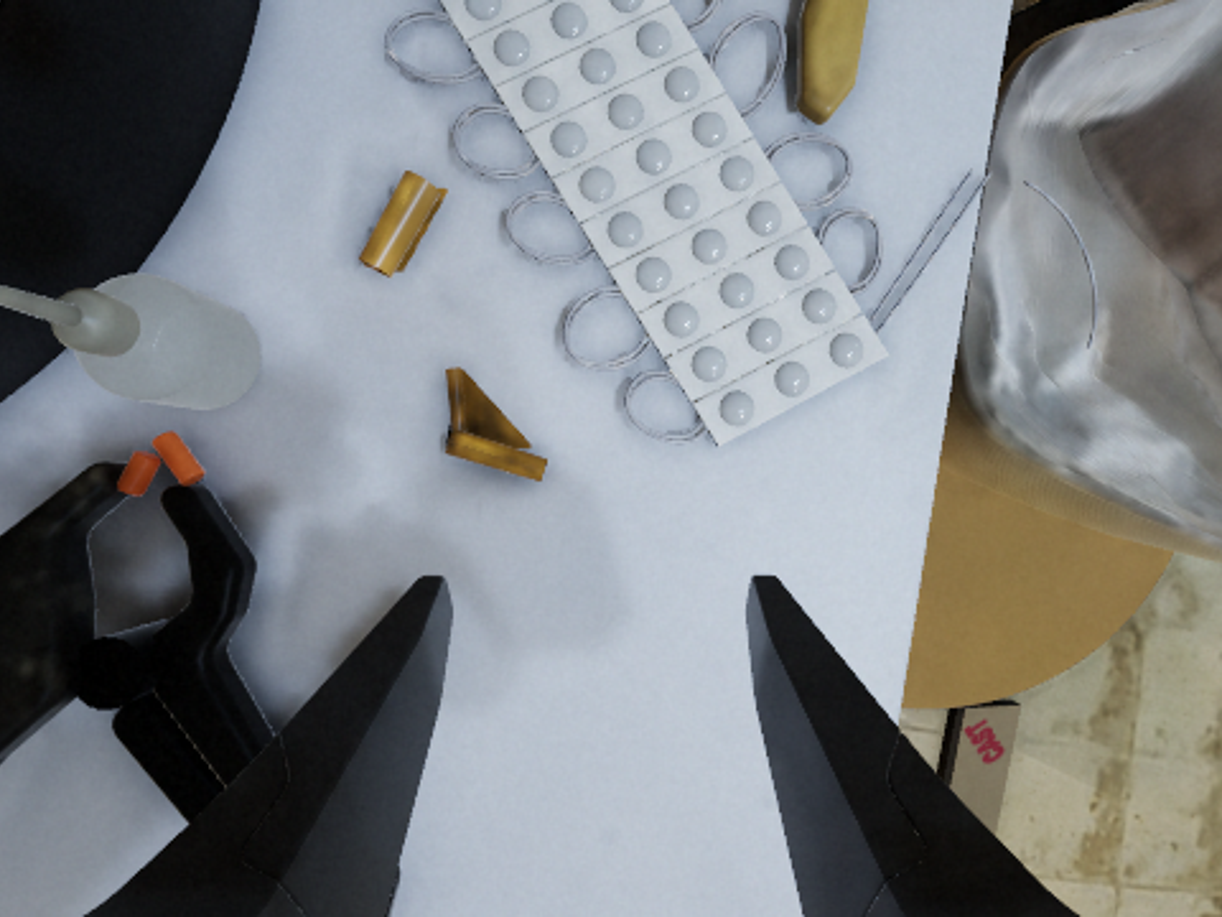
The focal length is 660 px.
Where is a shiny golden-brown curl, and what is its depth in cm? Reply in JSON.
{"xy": [408, 199], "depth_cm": 24.3}
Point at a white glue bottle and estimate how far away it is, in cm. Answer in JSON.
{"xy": [212, 342], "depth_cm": 21.7}
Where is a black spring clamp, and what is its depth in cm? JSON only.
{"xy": [54, 663], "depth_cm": 21.0}
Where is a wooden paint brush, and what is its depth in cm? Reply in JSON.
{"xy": [831, 29], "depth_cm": 25.7}
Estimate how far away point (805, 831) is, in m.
0.090
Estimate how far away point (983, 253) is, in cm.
37.7
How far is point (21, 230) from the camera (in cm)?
19.9
